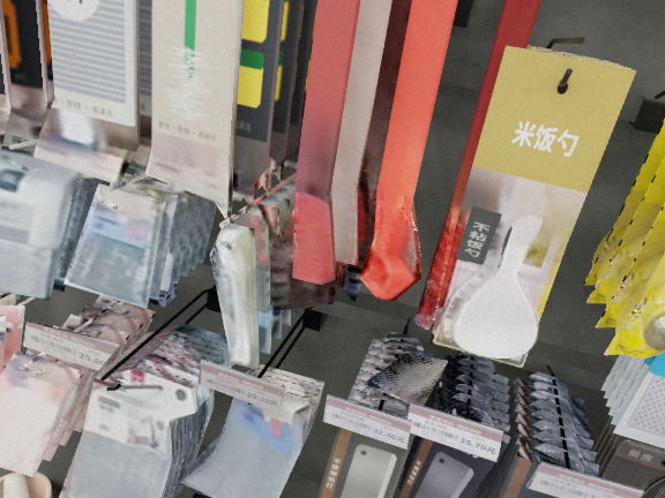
- Camera distance of pixel (214, 477)? Use inches. Reply in plain English.
- It's roughly 32.2 inches from the lens.
- How far does the camera sit from pixel (151, 423)? Use inches. Reply in plain English.
- Around 29.5 inches.
- Estimate the camera's range to pixel (412, 483). Use inches. Reply in plain English.
- I'd estimate 30.6 inches.
- how far pixel (214, 477) from pixel (456, 361)
Use inches. Reply in plain English.
- My estimate is 15.9 inches.
- Estimate depth: pixel (88, 432). Use inches. Reply in plain English.
- It's 31.4 inches away.
- Pixel (256, 491) is less than 40 inches from camera, true? (Y/N)
- Y
- Estimate how far from the lens pixel (456, 361) is. Use inches. Reply in plain English.
- It's roughly 33.1 inches from the lens.
